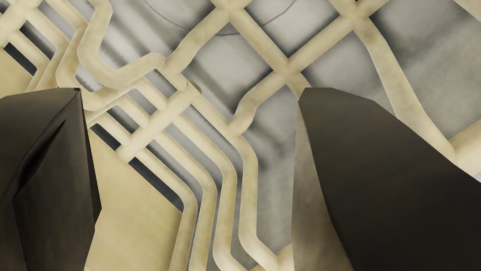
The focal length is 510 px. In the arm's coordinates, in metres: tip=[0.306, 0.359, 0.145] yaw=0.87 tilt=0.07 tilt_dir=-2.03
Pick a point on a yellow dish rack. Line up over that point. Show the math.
Yellow dish rack: at (158, 236)
Spot straight below the gripper: (237, 31)
Gap right in the picture ≈ -0.021 m
Gap up in the picture ≈ -0.053 m
Picture right, in the arm's axes = (cos(yaw), sin(yaw)) = (cos(0.87), sin(0.87)) = (0.645, 0.764)
Picture up, in the arm's axes = (-sin(yaw), cos(yaw)) = (-0.764, 0.645)
Move = gap right × picture right + gap up × picture up = -0.021 × (0.645, 0.764) + (-0.053) × (-0.764, 0.645) = (0.027, -0.050) m
Goal = tip + move = (0.306, 0.359) + (0.027, -0.050) = (0.333, 0.309) m
Length of the move = √(0.027² + (-0.050)²) = 0.057 m
Lined up to begin with (within 0.02 m)? 0.057 ≥ 0.02, so no
